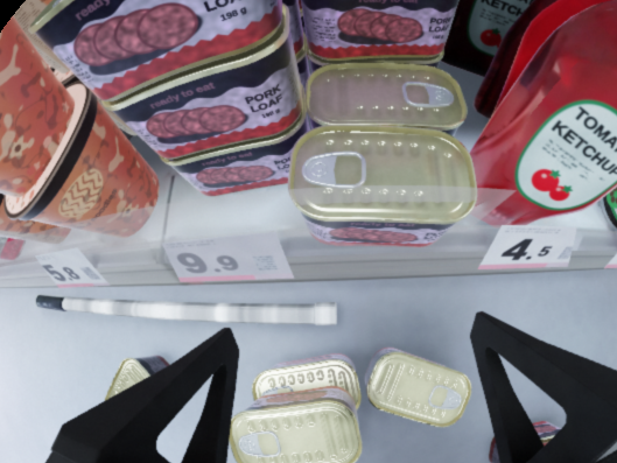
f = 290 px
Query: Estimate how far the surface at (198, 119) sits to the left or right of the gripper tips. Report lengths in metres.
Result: Left by 0.07m.
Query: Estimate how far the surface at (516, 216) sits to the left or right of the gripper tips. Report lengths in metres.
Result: Right by 0.11m.
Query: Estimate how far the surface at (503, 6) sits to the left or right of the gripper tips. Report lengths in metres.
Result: Right by 0.11m.
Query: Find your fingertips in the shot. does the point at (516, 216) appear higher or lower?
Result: Higher.
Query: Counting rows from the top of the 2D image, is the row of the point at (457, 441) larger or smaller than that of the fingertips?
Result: Larger.
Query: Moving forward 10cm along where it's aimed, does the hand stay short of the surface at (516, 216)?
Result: Nope.
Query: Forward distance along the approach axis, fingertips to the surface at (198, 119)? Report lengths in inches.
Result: 2in.
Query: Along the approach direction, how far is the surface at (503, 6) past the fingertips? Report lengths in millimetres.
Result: 118mm.
